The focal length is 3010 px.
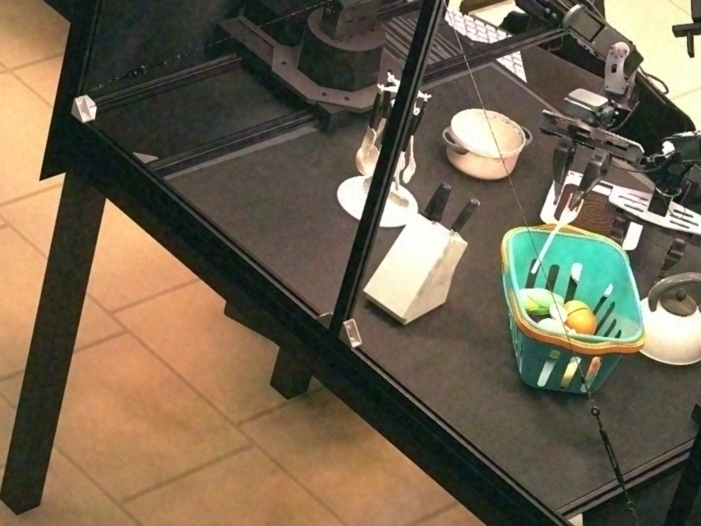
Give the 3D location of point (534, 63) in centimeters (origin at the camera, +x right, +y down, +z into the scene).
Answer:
(33.1, -35.8, 541.3)

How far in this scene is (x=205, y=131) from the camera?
455.1 cm

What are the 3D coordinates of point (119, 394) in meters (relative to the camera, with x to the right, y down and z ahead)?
(-0.400, 0.228, 5.214)

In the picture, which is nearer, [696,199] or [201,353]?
[696,199]

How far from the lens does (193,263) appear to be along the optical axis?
14.454 ft

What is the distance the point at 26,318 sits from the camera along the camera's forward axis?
532.5 cm

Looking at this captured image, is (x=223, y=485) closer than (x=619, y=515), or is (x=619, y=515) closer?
(x=619, y=515)

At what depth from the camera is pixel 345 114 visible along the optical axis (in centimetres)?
461.5

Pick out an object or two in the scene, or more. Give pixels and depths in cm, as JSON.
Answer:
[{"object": "kettle", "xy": [673, 305], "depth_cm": 432.0}, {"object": "knife block", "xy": [407, 298], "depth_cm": 424.7}, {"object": "black-handled knife", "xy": [460, 219], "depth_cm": 422.6}, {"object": "round container", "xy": [474, 133], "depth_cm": 468.1}, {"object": "toy fork", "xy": [572, 215], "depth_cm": 421.4}]

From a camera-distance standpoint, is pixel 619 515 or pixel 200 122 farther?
pixel 200 122

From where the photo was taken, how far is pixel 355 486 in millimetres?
5159

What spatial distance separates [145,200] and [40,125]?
1.449 m

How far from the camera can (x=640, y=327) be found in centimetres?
417.3

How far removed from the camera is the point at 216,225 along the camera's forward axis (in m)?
4.331

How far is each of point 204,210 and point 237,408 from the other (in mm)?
932

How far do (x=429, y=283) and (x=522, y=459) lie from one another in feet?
1.034

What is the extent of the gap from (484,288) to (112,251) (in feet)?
4.307

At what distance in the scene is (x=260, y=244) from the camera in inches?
171.27
